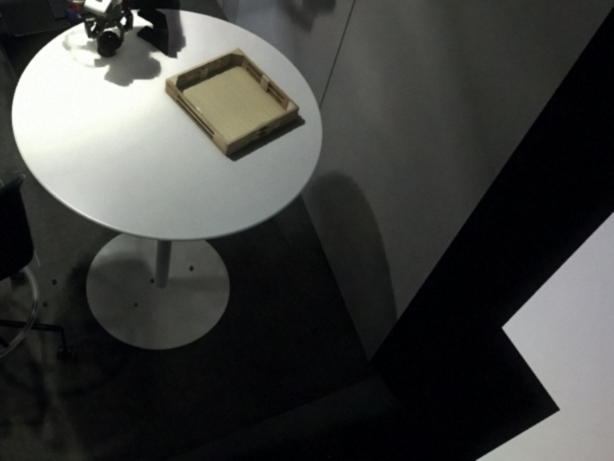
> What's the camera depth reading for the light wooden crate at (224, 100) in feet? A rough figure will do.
approx. 7 feet
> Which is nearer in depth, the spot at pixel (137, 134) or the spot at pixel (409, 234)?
the spot at pixel (137, 134)
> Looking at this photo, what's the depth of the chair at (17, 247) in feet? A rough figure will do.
approx. 7 feet
